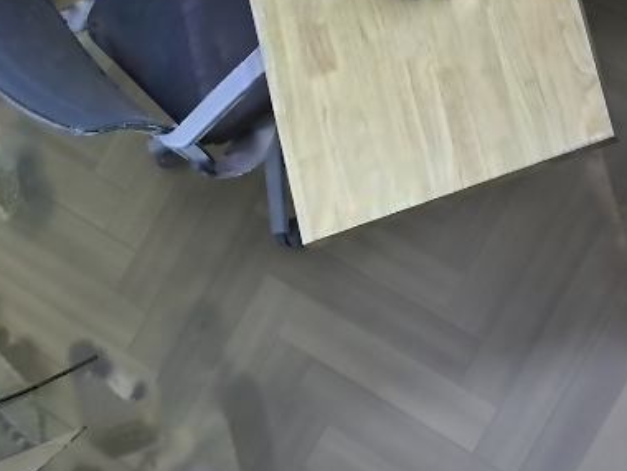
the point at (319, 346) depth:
13.2 ft
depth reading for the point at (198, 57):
12.2 ft
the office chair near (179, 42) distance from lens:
12.3 ft
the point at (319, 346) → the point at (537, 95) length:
3.2 ft
